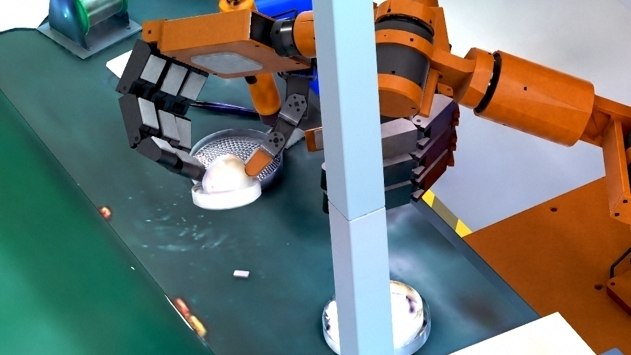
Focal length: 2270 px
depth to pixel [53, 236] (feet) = 9
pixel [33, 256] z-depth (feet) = 9
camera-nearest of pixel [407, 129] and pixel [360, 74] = pixel [360, 74]
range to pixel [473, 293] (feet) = 8
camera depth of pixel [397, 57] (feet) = 8
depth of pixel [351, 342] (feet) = 7
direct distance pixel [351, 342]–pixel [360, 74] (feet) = 1
